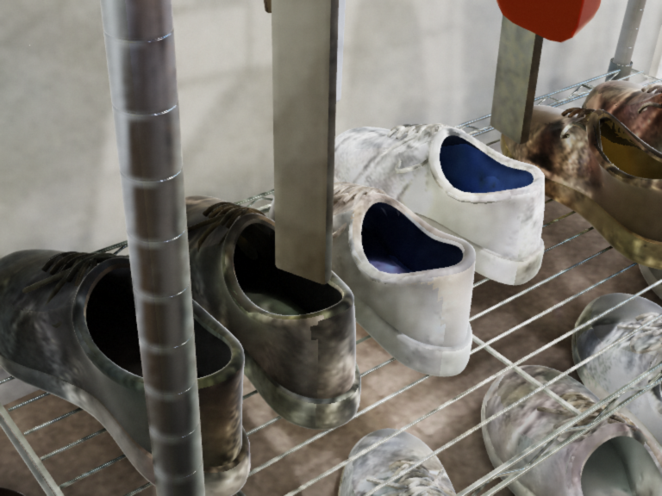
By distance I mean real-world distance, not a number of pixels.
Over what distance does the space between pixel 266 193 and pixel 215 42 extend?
0.517 ft

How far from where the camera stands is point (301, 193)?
0.773ft

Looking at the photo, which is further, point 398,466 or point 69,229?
point 69,229

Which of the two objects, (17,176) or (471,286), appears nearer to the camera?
(471,286)

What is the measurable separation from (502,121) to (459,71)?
30.58 inches

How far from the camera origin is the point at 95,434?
616 mm

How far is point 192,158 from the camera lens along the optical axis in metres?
0.862

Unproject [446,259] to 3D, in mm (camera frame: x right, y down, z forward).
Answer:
(89, 9, 694)

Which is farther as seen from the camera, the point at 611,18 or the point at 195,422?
the point at 611,18

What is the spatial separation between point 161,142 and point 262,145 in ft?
2.026

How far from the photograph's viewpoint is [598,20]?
1207 mm

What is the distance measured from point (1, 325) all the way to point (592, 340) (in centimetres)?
54.8

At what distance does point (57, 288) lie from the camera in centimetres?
60.4

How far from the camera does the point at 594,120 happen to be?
810 millimetres

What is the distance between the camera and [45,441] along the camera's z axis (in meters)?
0.803

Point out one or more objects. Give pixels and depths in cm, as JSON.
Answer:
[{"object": "wire shoe rack", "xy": [149, 27], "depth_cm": 27.7}]

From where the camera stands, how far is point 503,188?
806 millimetres

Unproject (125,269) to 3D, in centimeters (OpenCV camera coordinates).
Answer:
(-14.2, 1.5, 61.6)
